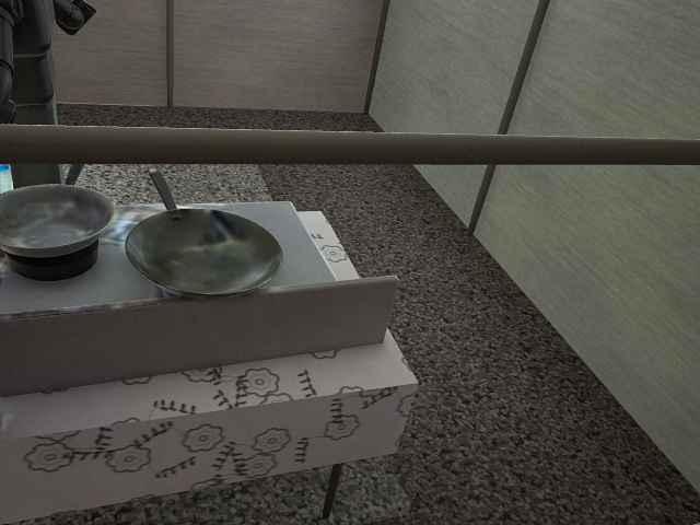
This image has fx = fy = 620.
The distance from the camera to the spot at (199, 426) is 117 cm.
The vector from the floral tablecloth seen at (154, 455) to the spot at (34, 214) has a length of 57 cm.
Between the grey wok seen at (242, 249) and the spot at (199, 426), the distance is 38 cm.
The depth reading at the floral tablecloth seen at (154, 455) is 117 cm.
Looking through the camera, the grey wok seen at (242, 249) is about 134 cm away.
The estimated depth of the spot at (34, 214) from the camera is 131 cm.
